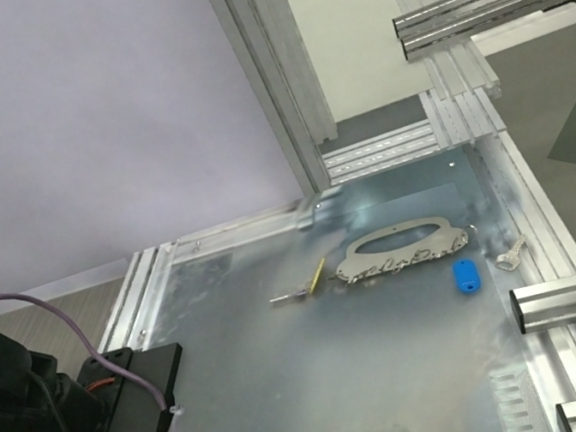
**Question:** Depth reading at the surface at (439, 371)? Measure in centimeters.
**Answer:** 42.5cm

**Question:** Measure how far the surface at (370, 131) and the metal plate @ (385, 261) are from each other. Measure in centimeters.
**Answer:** 30.9cm

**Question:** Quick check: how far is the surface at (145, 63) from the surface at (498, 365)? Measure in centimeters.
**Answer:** 50.9cm

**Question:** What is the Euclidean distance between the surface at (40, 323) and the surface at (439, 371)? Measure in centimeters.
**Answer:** 60.6cm

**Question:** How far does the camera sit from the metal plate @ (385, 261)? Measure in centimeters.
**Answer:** 54.9cm

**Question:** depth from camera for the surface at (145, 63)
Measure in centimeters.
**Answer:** 61.2cm

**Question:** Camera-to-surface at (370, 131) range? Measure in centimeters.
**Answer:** 79.5cm

